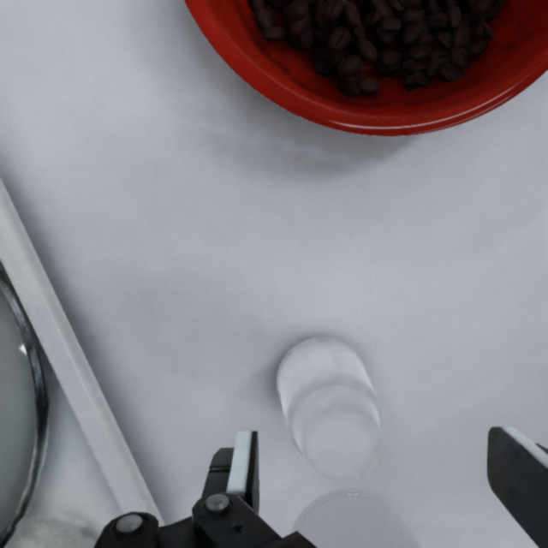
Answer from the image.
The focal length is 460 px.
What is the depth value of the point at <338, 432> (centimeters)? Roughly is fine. 17 centimeters
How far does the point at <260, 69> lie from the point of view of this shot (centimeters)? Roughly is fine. 17 centimeters
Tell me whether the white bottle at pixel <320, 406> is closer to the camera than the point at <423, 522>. Yep
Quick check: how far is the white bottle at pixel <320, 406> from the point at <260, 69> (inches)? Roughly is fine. 5 inches
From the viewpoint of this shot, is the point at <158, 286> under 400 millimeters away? Yep
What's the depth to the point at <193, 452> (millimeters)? 240 millimeters
